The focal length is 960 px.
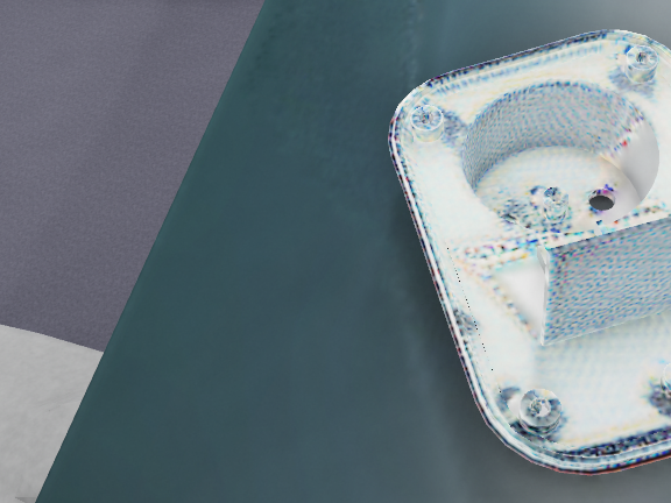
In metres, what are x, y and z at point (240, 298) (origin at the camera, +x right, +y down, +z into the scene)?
(-0.018, 0.009, 0.185)

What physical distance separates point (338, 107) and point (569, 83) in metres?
0.054

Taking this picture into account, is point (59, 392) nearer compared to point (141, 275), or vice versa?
point (141, 275)

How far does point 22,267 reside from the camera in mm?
1144

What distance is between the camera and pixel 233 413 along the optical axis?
0.563 ft

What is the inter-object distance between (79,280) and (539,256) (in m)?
1.023

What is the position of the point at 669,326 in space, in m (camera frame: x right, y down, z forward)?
(0.051, 0.011, 0.145)

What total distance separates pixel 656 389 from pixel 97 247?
105.7 cm

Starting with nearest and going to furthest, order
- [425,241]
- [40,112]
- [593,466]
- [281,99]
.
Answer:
[593,466] < [425,241] < [281,99] < [40,112]

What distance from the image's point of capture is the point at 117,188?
119.1 centimetres

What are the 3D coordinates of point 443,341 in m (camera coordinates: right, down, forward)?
(0.020, 0.016, 0.173)

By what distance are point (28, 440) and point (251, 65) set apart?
1.384 ft

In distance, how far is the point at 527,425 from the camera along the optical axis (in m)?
0.138

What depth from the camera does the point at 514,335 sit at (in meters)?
0.148

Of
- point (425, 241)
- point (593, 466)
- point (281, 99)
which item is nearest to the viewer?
point (593, 466)

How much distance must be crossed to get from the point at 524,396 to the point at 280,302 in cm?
6.0

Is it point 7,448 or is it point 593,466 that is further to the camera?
point 7,448

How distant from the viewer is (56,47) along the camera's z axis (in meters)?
1.353

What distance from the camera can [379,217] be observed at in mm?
191

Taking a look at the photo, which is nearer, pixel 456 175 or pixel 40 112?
pixel 456 175

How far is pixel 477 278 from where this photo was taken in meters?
0.155

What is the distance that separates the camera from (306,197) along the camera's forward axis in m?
0.196

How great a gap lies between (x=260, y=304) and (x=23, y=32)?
1314mm
